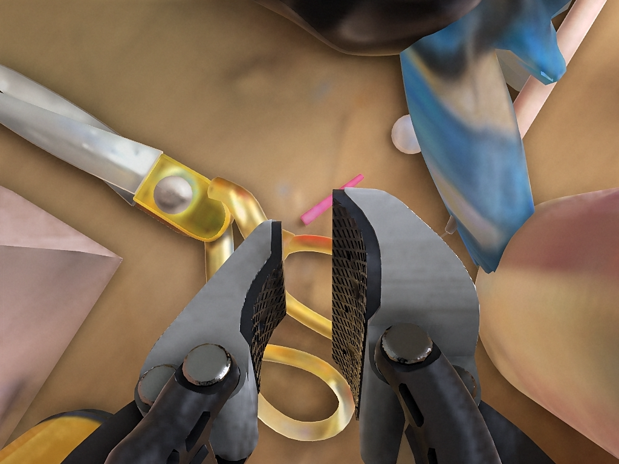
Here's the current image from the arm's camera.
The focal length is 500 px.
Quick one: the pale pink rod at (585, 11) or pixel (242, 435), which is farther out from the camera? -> pale pink rod at (585, 11)
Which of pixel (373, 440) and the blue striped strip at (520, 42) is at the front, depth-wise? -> pixel (373, 440)
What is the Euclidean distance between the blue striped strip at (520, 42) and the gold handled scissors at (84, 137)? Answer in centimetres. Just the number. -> 15.6
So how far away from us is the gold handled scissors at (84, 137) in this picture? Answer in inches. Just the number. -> 7.1
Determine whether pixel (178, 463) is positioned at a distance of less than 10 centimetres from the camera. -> Yes
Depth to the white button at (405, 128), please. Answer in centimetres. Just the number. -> 18.5
